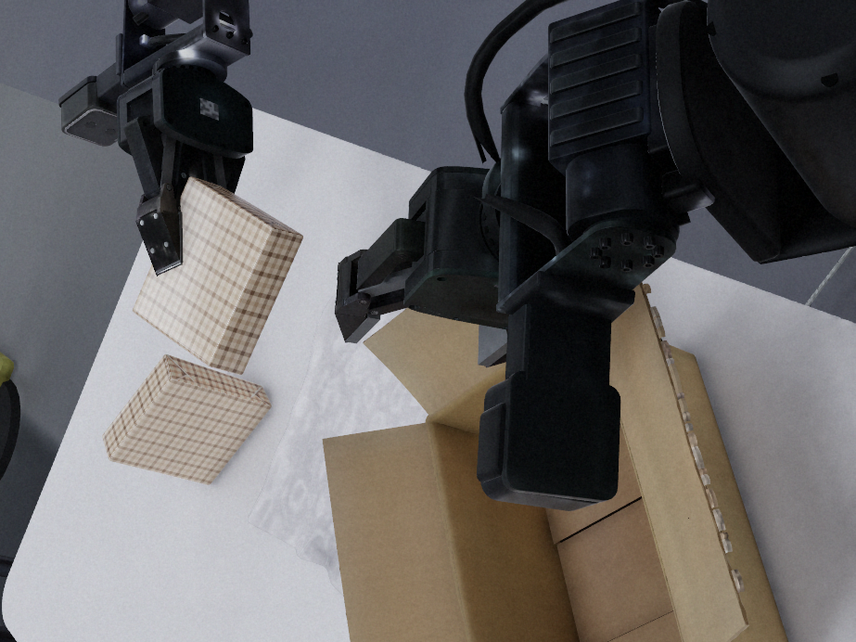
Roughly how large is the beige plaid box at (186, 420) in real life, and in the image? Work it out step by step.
Physical size ~ 10.7 cm
Edge pixels: (149, 470), (223, 373)
Size in the image = sqrt((223 - 149)**2 + (470 - 373)**2) = 122 px
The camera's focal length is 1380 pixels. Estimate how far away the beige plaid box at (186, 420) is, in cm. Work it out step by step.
Depth = focal length * physical size / size in the image = 1380 * 10.7 / 122 = 121.0 cm
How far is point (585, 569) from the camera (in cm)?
87.2
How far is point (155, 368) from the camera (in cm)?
114.3
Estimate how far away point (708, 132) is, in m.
0.485
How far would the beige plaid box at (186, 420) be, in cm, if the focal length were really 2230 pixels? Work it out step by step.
Depth = focal length * physical size / size in the image = 2230 * 10.7 / 122 = 195.6 cm
